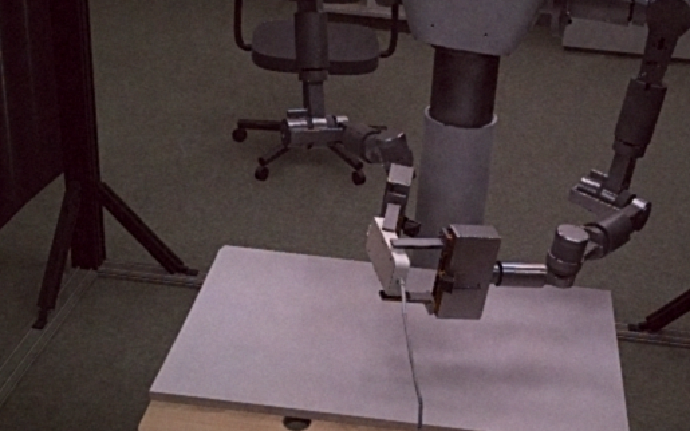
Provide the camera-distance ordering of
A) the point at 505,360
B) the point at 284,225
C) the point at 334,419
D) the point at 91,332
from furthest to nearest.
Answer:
the point at 284,225 → the point at 91,332 → the point at 505,360 → the point at 334,419

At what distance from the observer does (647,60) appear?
75.89 inches

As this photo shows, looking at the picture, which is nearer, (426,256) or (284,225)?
(426,256)

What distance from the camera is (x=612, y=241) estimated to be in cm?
185.0

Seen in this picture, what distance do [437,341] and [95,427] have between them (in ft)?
3.636

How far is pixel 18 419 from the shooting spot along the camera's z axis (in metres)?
2.603

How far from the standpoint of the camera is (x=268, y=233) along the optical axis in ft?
11.478

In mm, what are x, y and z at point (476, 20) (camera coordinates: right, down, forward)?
(259, -384, 1988)

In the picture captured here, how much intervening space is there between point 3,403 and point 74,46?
981 mm

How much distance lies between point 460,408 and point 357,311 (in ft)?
1.088

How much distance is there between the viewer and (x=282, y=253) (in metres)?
2.125

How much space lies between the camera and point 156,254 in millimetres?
3176

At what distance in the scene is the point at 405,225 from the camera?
184.7cm

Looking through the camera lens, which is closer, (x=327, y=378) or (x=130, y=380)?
(x=327, y=378)

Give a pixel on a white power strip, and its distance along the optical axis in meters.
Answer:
(391, 259), 1.679 meters

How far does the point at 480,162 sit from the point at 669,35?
495 millimetres

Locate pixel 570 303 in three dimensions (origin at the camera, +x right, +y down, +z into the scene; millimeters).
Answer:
(449, 175, 2006)

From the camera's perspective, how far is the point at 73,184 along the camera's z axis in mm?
3046
